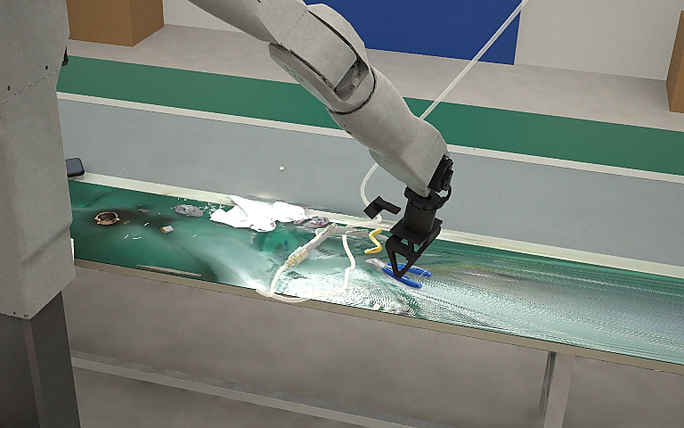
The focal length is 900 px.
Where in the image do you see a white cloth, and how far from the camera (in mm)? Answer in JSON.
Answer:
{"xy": [241, 217], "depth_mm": 1937}

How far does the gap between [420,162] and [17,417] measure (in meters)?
0.941

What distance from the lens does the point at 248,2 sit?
3.960 feet

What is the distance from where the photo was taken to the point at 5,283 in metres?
1.577

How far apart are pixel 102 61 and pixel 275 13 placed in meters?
1.749

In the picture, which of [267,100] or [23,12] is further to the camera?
[267,100]

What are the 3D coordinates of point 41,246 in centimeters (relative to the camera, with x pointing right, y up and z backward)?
(-52.8, -5.7, -157.9)

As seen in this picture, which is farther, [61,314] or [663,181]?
[663,181]

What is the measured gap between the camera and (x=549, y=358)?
2498 mm

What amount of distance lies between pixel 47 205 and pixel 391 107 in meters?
0.639

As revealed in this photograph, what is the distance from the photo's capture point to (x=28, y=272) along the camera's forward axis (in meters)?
1.569

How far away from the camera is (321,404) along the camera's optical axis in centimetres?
222.5

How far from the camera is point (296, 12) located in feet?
4.004

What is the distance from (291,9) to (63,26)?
51.5cm

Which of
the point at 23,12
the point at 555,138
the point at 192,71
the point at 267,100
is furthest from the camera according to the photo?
the point at 192,71

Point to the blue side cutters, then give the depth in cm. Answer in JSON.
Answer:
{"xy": [379, 263], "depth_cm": 178.5}

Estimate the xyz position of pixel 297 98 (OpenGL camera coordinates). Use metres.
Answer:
(-0.127, 0.333, -2.590)

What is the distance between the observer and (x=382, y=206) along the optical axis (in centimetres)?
170.8

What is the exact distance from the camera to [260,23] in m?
1.215
